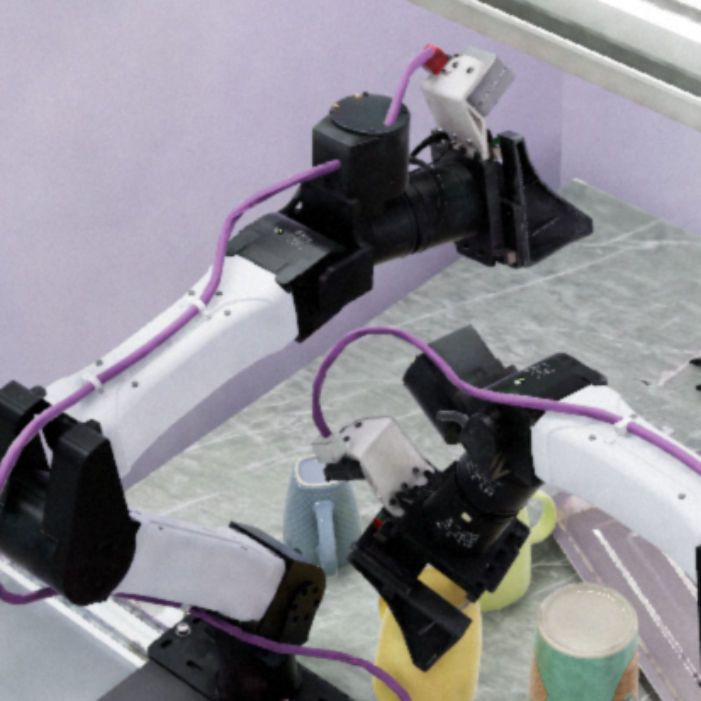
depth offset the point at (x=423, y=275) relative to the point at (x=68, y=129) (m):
0.42
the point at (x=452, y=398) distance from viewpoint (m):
1.40
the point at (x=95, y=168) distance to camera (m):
1.74
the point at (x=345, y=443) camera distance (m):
1.47
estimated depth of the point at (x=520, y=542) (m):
1.51
